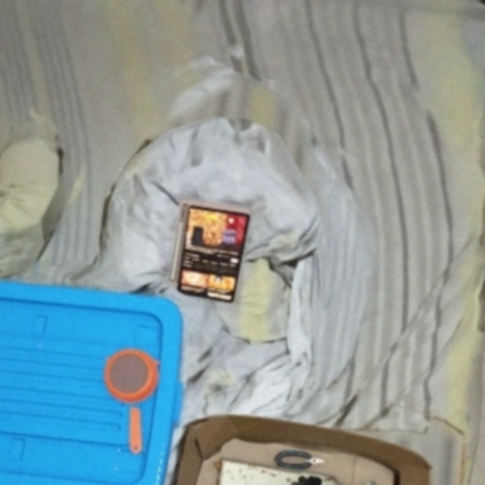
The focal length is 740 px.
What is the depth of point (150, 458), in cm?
172.6
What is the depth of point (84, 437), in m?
1.74
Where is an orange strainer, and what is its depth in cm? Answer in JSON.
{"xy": [132, 368], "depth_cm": 173.3}
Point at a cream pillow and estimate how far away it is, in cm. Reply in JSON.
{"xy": [12, 246], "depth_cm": 186.3}
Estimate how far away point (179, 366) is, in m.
1.80
